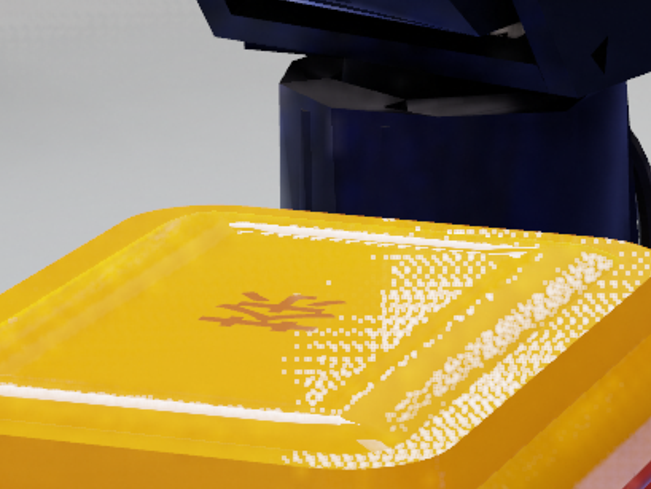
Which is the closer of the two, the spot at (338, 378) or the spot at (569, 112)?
spot at (338, 378)

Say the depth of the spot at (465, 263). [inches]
17.5

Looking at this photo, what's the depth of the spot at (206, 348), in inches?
16.4

